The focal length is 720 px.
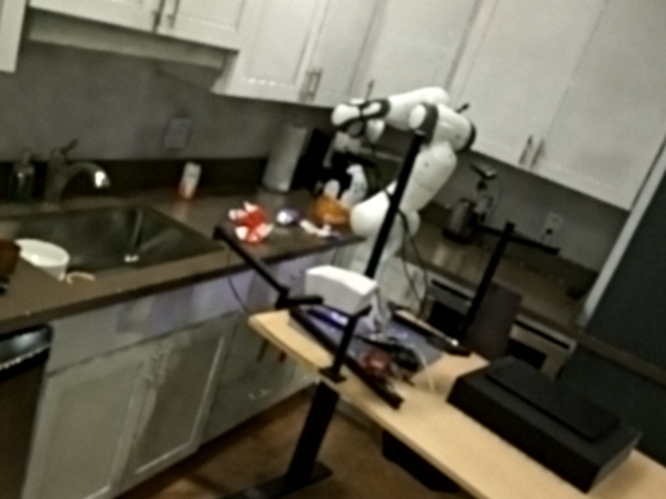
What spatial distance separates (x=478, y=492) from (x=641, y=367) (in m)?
1.299

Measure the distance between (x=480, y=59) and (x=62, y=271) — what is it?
205.8cm

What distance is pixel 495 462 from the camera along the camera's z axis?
183.6cm

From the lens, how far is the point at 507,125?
3.203 metres

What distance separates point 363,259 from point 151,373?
733 millimetres

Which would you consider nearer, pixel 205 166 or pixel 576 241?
pixel 205 166

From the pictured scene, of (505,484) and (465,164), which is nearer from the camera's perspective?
(505,484)

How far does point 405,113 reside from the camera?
2.220 metres

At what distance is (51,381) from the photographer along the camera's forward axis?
1.735 meters

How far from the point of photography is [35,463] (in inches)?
71.40

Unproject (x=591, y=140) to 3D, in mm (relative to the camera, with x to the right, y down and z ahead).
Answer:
(1062, -445, 3054)

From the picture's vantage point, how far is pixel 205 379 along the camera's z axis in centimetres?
245.5

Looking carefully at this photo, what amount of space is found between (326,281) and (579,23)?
1.863 m

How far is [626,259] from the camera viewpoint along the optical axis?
2.703 m

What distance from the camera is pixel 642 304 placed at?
2694 millimetres

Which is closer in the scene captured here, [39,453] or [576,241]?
[39,453]

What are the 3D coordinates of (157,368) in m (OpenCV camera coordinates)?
(-0.517, 0.351, 2.076)
